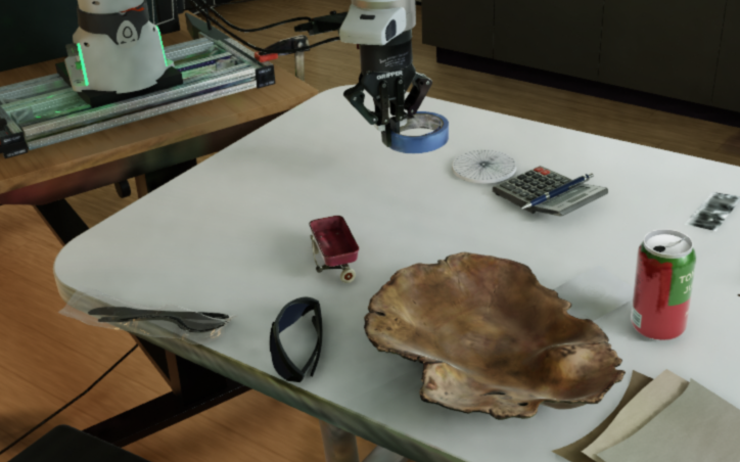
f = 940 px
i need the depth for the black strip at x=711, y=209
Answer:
135 cm.
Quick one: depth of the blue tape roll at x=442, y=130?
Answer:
137 cm.
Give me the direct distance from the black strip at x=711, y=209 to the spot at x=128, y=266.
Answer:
83 cm.
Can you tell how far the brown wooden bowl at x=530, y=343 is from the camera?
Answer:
109 cm.
